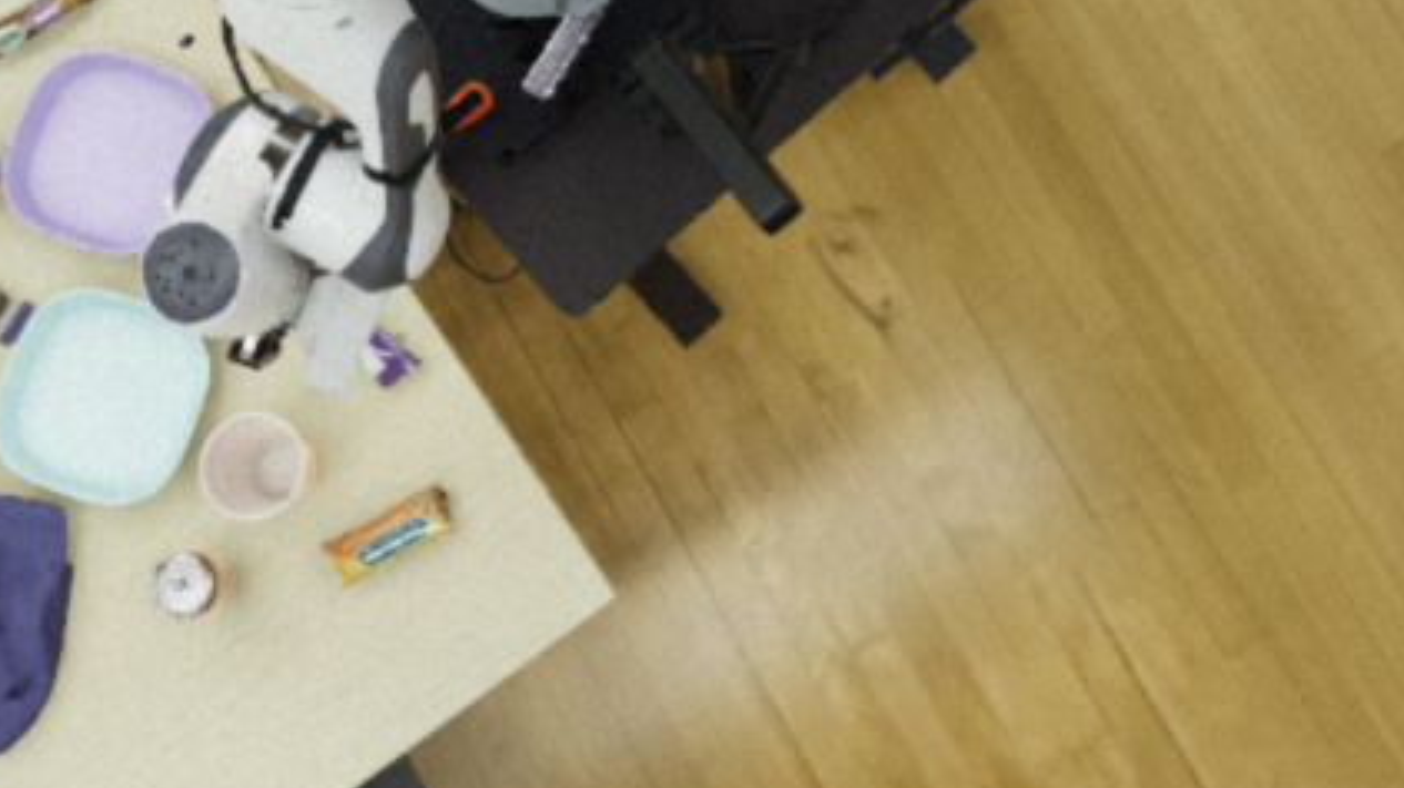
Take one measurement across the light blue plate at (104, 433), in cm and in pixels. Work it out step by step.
True size ~ 18.5 cm
Edge pixels: (67, 494), (132, 299)
Size in pixels = sqrt((132 - 67)**2 + (494 - 299)**2) = 206 px
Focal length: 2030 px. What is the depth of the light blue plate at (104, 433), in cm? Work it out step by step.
Depth = focal length * true size / size in pixels = 2030 * 18.5 / 206 = 182.3 cm
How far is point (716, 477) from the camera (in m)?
2.59
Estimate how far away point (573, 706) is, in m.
2.53
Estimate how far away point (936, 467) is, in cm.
259.8
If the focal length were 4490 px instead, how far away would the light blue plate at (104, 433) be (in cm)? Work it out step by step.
Depth = focal length * true size / size in pixels = 4490 * 18.5 / 206 = 403.2 cm
